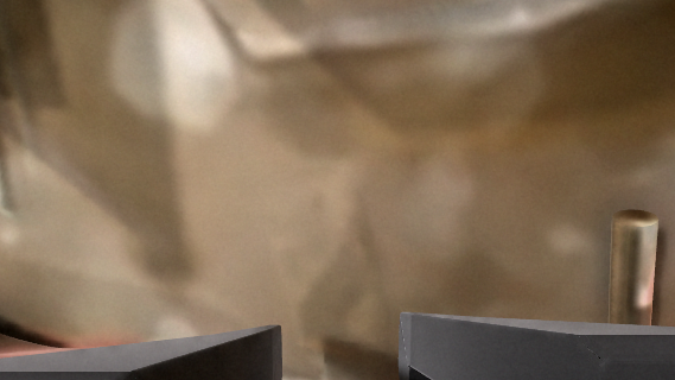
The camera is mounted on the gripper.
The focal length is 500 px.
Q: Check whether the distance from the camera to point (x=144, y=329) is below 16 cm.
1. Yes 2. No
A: 1. Yes
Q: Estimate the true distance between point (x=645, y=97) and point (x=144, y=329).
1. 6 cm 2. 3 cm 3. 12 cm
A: 3. 12 cm
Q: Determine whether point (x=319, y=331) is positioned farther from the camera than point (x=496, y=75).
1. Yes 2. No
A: 1. Yes
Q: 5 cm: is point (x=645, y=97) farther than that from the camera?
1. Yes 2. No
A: 1. Yes
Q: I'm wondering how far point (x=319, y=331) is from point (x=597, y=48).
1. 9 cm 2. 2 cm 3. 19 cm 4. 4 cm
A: 1. 9 cm
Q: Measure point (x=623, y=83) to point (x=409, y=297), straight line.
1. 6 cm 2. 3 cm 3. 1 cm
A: 1. 6 cm
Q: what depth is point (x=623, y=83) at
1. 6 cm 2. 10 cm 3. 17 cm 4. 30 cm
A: 2. 10 cm
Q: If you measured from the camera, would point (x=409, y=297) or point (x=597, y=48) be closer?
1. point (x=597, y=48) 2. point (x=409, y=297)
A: 1. point (x=597, y=48)
